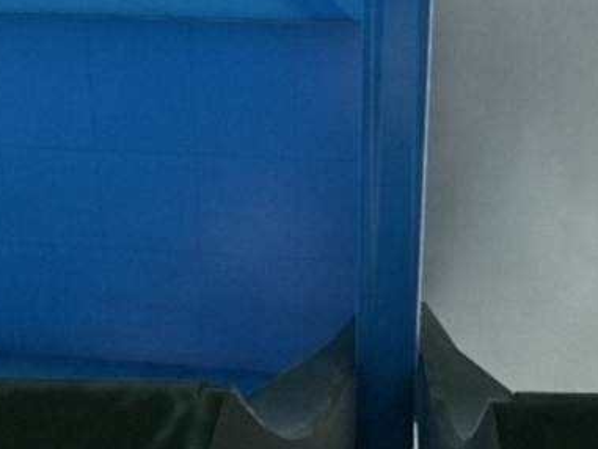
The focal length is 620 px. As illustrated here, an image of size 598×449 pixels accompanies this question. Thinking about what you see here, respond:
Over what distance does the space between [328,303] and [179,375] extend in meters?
0.060

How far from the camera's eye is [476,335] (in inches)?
9.15

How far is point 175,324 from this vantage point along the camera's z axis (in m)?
0.231

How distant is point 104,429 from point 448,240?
203 millimetres

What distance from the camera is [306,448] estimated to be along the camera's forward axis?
0.063 metres

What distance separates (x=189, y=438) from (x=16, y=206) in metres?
0.221

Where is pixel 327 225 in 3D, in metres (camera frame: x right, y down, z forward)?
(0.010, 0.000, 0.209)

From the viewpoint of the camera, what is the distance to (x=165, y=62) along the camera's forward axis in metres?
0.211

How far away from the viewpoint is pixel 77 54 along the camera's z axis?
0.218 metres

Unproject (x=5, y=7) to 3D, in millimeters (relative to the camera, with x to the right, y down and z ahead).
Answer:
(-89, -67, 212)

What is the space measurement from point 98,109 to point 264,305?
0.085m

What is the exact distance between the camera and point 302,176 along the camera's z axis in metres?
0.207

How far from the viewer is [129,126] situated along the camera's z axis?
219 millimetres

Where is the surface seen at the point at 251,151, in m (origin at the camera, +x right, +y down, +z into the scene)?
(-0.015, -0.024, 0.210)

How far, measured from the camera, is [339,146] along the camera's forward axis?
0.663 ft

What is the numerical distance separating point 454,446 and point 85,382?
0.033 metres

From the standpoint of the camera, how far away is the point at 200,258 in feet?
0.731

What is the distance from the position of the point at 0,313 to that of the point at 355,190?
140mm
